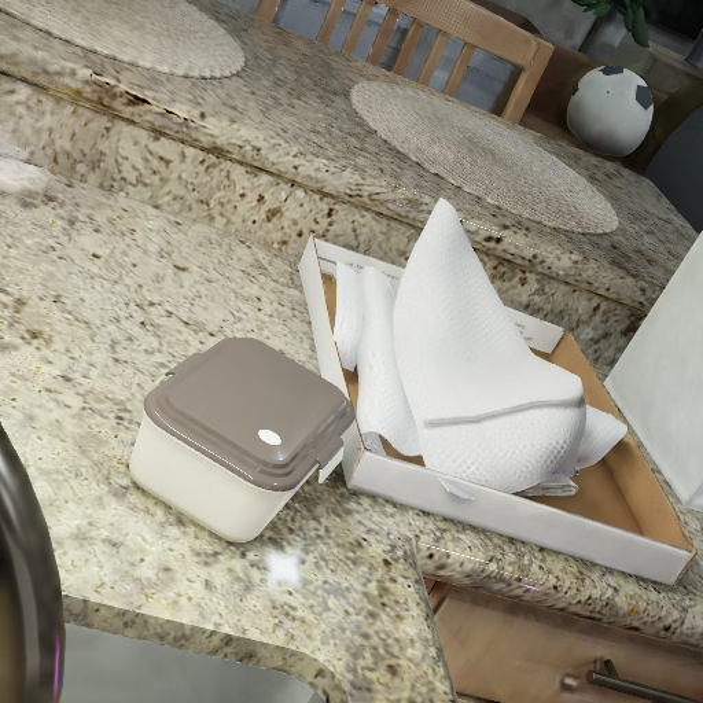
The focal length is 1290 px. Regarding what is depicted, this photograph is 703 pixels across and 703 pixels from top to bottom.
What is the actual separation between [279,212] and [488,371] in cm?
33.3

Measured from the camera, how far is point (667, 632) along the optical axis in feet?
3.67

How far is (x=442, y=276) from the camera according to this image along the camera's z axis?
125.6 centimetres

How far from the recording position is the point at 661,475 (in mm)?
1350

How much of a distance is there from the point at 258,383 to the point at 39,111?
48.3cm

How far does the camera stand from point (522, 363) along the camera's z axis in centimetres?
119.1

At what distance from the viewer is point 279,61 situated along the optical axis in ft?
5.31

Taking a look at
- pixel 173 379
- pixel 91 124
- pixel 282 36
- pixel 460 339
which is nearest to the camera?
pixel 173 379

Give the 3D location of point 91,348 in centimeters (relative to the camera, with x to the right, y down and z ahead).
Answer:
(-21.4, -0.3, 106.4)

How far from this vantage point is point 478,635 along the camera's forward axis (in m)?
1.13

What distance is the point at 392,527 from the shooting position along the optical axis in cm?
103.1

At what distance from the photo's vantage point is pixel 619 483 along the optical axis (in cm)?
127.6

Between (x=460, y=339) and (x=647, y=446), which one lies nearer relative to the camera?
(x=460, y=339)

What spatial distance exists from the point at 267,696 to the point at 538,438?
0.34m

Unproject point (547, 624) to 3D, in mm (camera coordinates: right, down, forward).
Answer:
(172, 240, 1138)

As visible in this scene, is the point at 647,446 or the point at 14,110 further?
the point at 647,446

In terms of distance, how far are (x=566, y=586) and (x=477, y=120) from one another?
88.2cm
